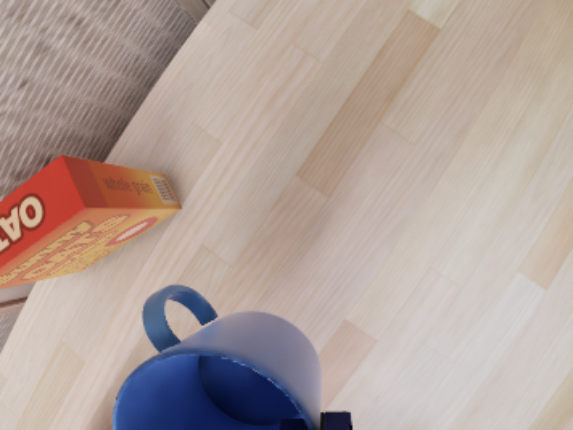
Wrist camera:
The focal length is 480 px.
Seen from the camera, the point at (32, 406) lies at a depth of 46.5 centimetres.
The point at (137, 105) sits 48.3 centimetres from the camera.
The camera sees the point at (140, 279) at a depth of 44.2 centimetres.
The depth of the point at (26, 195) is 27.3 centimetres.
